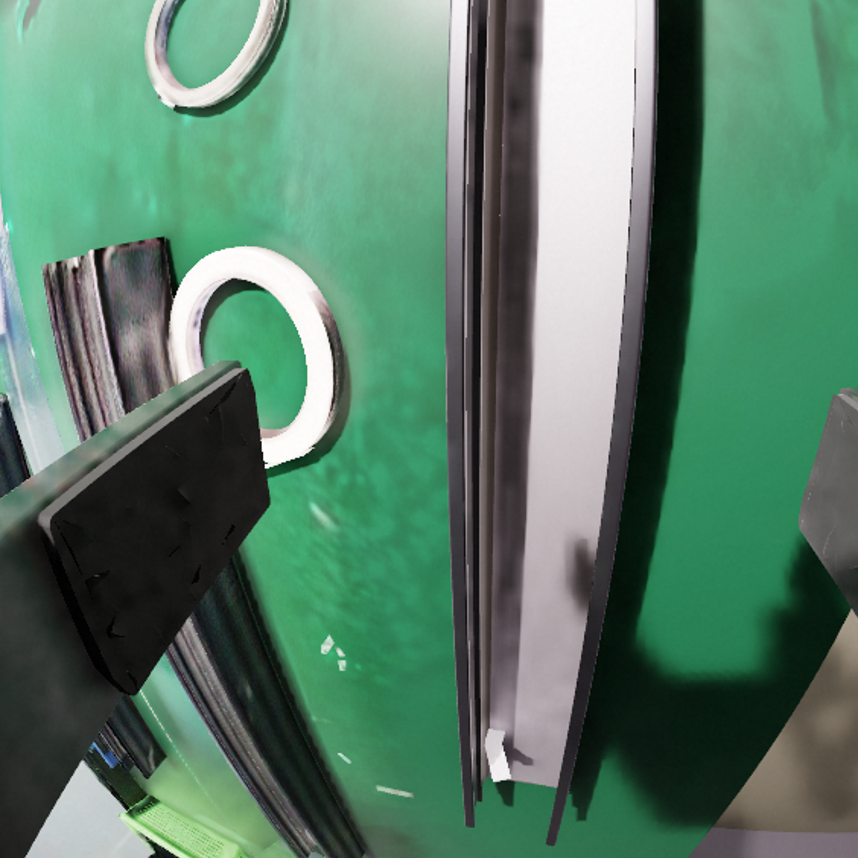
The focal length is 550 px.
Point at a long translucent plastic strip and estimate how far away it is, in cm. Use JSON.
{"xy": [38, 420], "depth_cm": 32.5}
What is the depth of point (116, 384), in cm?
21.1
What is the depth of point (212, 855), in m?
0.59
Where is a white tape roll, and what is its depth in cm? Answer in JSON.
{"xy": [306, 303], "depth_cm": 21.2}
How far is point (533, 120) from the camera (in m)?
0.17
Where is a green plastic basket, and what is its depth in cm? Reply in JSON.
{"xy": [172, 822], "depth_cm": 63.7}
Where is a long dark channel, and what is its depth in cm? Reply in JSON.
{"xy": [519, 624], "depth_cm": 25.3}
